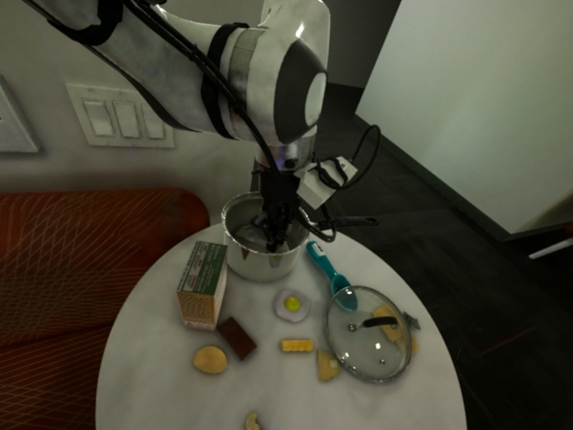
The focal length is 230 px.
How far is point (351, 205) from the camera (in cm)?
202.4
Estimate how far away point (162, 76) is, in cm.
20.8
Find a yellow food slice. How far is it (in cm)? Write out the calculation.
Location: (216, 363)
Edges: (193, 359), (226, 359)
Size in pixels = 226 - 193 = 33 px
Actual size ~ 5.0 cm
Distance = focal length * actual size / size in pixels = 230 * 5.0 / 33 = 34.8 cm
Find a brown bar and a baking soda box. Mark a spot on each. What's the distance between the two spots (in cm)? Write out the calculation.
Brown bar: pixel (243, 346), depth ~ 37.2 cm
Baking soda box: pixel (199, 284), depth ~ 31.0 cm
Gap across the image ~ 12.1 cm
Depth gap = 37.2 - 31.0 = 6.2 cm
Straight-line distance = sqrt(gap across the image**2 + depth gap**2) = sqrt(12.1**2 + 6.2**2) = 13.6 cm
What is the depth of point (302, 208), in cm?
185.3
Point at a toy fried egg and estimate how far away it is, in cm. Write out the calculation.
Location: (285, 306)
Edges: (275, 297), (307, 313)
Size in pixels = sqrt((307 - 275)**2 + (313 - 297)**2) = 36 px
Actual size ~ 6.7 cm
Distance = focal length * actual size / size in pixels = 230 * 6.7 / 36 = 42.8 cm
